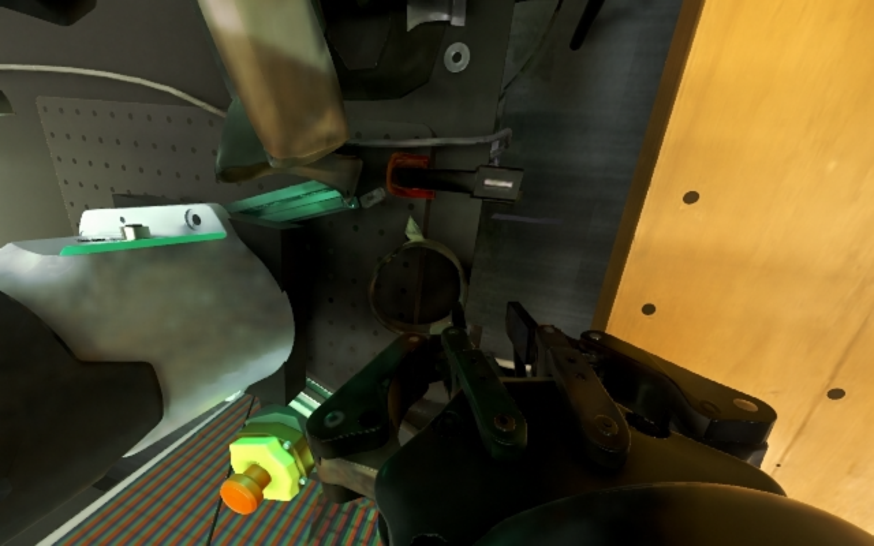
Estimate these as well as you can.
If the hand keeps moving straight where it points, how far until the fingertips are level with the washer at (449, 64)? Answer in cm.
7.3 cm.
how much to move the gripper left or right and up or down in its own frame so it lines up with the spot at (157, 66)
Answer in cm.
Left: 30.0 cm / up: 19.9 cm.
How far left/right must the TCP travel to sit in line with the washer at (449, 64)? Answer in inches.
Left: 0.7 in.
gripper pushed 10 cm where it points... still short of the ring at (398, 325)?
Nope.
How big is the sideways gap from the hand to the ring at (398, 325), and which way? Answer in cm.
Left: 6.3 cm.
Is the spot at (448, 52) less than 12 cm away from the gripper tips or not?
Nope.
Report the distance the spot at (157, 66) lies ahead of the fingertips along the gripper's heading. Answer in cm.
14.6 cm.
